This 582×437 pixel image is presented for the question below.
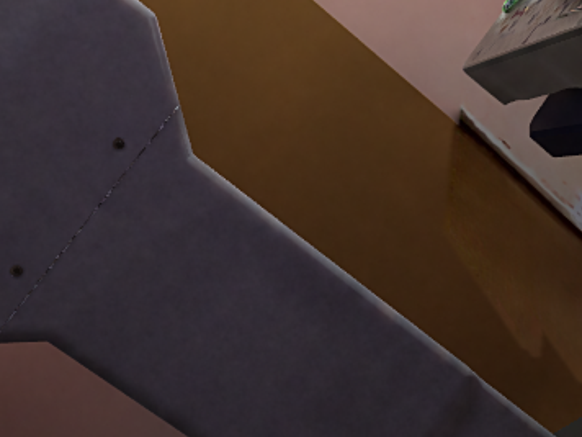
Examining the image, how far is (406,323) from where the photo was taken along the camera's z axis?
2.485 feet

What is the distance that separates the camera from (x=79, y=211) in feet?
2.305

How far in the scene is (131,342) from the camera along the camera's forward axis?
709 millimetres

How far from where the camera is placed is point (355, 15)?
4.960 feet

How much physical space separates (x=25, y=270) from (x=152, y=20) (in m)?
0.185

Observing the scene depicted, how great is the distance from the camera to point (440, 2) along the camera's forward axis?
145.8 cm

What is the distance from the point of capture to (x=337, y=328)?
743 millimetres

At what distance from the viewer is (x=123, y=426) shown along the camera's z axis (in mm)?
2255

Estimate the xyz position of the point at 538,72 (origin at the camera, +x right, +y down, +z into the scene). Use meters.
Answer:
(0.232, -0.137, 0.960)

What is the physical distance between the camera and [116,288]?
0.707 meters

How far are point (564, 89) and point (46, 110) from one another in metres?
0.523

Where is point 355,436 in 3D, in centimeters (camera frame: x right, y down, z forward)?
(4.6, 15.6, 74.5)

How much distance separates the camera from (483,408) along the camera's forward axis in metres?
0.779

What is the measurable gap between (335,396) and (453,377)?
0.091 meters

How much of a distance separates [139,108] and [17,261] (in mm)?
126

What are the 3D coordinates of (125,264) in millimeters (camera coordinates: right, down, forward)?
(-109, 30, 709)
